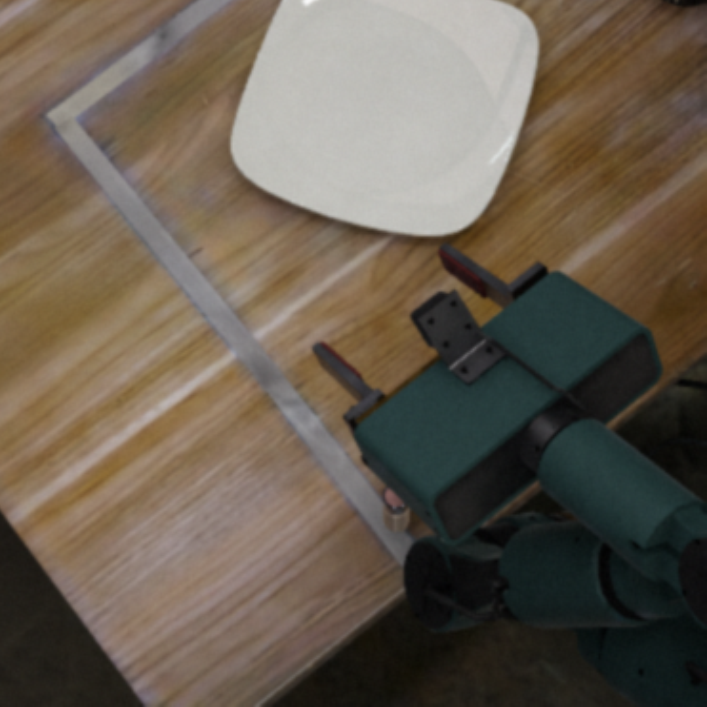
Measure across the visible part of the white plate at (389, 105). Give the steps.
True span ≈ 21.1 cm
Edge pixels: (255, 61), (516, 139)
Span in pixels = √((516 - 255)² + (139 - 61)²) = 272 px
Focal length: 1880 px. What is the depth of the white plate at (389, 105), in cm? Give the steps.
Distance = focal length · true span / span in pixels = 1880 · 21.1 / 272 = 145.8 cm
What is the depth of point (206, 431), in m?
1.39
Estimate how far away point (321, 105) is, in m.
1.46
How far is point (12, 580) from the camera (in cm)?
228.8
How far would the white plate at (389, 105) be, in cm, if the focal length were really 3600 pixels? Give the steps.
Distance = focal length · true span / span in pixels = 3600 · 21.1 / 272 = 279.3 cm
